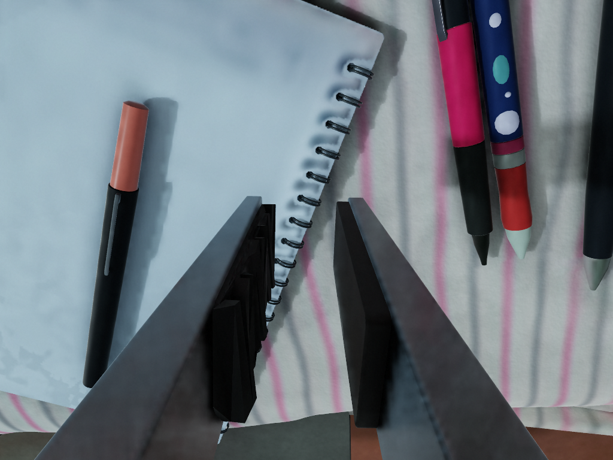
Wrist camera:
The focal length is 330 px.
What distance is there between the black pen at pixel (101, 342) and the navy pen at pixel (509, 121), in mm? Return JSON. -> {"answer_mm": 186}
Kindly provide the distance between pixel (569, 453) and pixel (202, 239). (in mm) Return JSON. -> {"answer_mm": 1164}
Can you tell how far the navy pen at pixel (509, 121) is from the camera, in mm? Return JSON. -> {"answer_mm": 115}
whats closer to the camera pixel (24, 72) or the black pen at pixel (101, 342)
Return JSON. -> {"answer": "pixel (24, 72)"}
